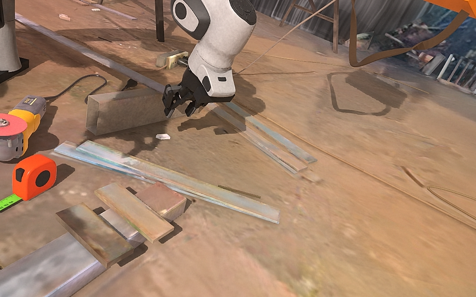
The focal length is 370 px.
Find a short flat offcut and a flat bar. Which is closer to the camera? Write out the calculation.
Short flat offcut: at (145, 219), depth ≈ 64.4 cm
Flat bar: at (125, 162), depth ≈ 84.3 cm
Comparison: 64.4 < 84.3
Closer: short flat offcut
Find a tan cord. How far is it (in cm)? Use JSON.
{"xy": [373, 176], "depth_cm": 114.6}
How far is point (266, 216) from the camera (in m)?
0.807
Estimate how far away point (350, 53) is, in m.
1.149
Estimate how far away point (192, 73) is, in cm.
81.6
